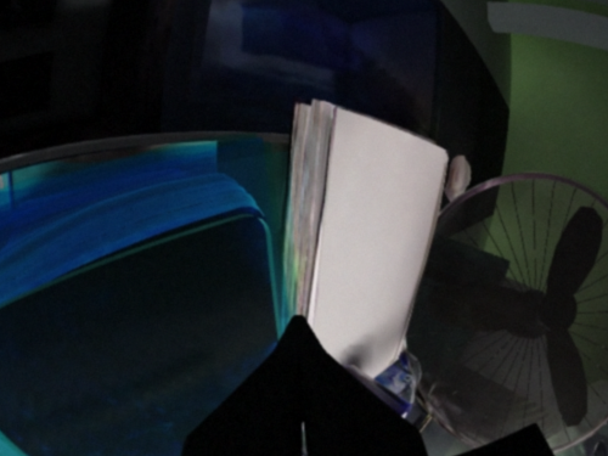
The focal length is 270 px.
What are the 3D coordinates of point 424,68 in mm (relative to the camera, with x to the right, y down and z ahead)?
(322, -443, 607)

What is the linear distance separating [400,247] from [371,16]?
0.761m

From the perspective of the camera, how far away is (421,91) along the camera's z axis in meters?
0.632

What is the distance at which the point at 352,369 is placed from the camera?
401 millimetres

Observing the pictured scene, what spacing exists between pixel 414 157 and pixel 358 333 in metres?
0.284

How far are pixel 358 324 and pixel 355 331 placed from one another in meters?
0.014

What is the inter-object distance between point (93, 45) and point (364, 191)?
2.438ft

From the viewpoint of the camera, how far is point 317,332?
0.325m

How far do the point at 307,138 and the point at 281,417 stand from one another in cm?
25.7

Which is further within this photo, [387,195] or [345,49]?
[345,49]

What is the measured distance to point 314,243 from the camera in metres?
0.283

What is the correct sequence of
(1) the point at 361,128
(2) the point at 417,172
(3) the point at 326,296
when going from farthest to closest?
1. (2) the point at 417,172
2. (3) the point at 326,296
3. (1) the point at 361,128

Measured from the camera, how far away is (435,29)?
549 mm

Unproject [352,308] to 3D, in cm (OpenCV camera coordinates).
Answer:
(6.7, 11.1, 36.3)

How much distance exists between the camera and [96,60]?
17.97 inches

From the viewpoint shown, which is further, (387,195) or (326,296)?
(387,195)

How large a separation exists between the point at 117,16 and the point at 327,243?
3.237ft

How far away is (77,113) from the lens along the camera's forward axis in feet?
1.553

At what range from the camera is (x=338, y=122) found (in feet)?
0.820

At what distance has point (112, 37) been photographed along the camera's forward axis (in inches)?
22.37

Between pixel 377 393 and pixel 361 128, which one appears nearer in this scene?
pixel 361 128

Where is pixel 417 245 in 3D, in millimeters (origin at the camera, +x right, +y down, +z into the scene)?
(203, 28, 457)

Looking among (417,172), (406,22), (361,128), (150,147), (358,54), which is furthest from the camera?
(358,54)
